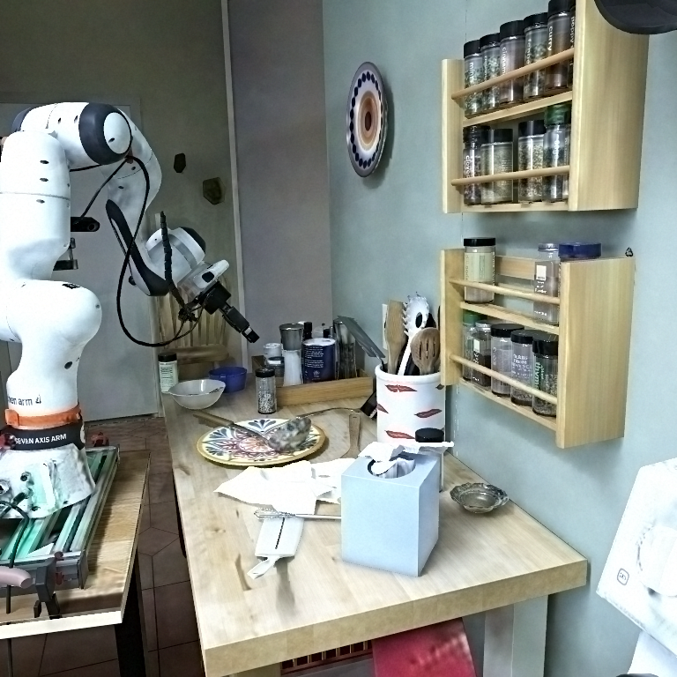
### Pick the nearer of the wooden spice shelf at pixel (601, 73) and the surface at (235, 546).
the wooden spice shelf at pixel (601, 73)

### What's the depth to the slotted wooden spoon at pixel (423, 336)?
112.5cm

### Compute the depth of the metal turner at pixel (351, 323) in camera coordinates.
129.8cm

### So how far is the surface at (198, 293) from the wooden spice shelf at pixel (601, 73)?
105.5cm

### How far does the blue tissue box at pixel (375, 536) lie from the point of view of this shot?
85.3cm

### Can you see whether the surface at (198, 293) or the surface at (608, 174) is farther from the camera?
the surface at (198, 293)

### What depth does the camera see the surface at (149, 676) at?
123.7cm

